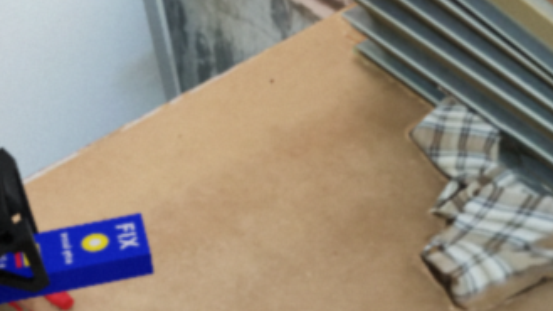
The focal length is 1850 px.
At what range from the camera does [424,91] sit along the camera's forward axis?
1885 millimetres

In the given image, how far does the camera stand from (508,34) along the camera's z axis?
5.426ft

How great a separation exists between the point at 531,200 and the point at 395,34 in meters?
0.279

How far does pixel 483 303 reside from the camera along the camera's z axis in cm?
165.2

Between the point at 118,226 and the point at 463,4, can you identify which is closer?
the point at 118,226

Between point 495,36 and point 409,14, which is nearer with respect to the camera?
point 495,36

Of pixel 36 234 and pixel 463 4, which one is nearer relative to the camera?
pixel 36 234

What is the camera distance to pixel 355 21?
1919 millimetres

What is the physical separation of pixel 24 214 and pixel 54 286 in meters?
0.064

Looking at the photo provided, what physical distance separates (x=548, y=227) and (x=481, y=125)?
144 millimetres

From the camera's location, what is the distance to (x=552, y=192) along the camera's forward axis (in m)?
1.713

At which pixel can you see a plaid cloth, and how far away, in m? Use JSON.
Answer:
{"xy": [483, 173], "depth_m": 1.747}

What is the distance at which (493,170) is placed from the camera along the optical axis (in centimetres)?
174.1

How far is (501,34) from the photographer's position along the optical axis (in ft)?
5.457

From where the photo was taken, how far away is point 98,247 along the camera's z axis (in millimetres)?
1472

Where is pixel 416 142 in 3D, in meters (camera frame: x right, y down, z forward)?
(0.138, -0.013, 1.827)

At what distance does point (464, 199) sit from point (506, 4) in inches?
7.59

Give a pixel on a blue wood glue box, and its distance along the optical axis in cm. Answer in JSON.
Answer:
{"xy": [100, 259], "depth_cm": 146.0}

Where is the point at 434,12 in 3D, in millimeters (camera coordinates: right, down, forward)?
(154, -140, 1803)
